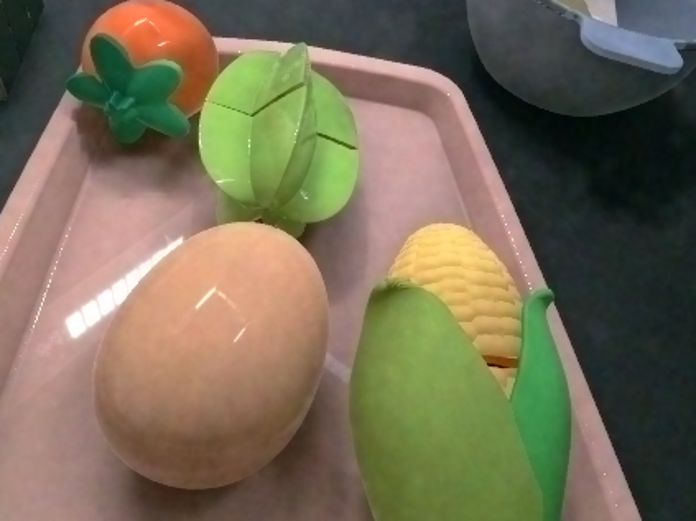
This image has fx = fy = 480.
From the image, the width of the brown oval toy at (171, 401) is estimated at 1.5 inches.
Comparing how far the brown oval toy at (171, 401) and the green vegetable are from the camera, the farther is the green vegetable.
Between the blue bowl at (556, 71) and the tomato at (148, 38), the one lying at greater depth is the blue bowl.
